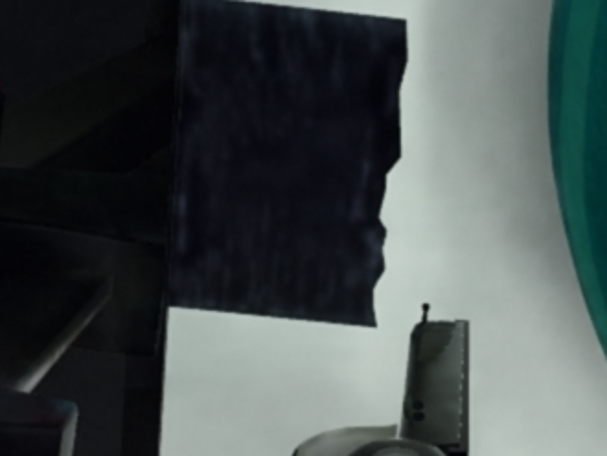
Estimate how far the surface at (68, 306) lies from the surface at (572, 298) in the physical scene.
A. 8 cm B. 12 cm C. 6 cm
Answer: A
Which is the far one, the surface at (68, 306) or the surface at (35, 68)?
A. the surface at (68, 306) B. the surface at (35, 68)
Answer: B
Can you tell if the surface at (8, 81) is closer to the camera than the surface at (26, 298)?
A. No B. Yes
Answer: A
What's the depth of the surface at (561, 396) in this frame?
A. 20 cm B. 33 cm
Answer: A
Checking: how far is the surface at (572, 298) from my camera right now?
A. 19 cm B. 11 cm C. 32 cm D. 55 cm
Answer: A
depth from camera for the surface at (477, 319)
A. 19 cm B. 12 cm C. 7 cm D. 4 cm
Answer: A
